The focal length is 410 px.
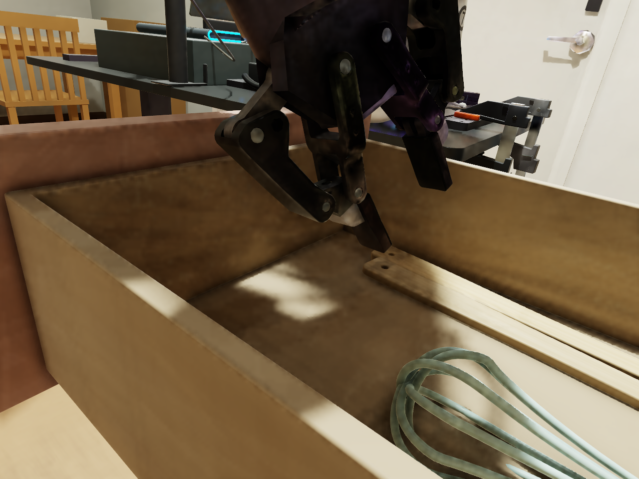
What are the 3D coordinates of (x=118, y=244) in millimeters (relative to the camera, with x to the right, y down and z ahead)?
(-98, 2, 199)

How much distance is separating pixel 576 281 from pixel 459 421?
16.6cm

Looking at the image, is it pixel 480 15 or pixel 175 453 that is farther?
pixel 480 15

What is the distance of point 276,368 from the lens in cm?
8.8

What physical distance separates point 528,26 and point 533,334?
74.63 inches

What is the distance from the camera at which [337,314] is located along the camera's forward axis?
0.249 meters

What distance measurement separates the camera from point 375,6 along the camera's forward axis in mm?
179

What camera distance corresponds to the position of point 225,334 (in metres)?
0.097

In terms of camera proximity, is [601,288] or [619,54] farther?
[619,54]

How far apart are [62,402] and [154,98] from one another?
0.907 metres

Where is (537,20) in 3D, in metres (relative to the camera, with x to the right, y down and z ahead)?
(0.895, -0.897, 1.681)

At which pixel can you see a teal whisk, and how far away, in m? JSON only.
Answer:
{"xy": [409, 377], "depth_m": 0.177}

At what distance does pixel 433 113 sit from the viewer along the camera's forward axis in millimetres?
214

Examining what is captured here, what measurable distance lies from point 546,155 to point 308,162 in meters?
1.834

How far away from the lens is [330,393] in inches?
7.53

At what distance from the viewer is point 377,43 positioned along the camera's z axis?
0.178m

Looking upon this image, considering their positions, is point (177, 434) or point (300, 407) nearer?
point (300, 407)

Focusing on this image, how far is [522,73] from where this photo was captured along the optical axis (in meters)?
1.768
